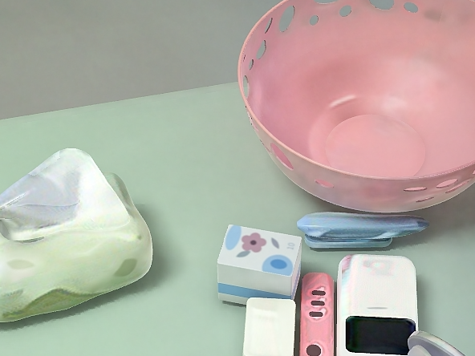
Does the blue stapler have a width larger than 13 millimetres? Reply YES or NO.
YES
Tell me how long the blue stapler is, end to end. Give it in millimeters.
108
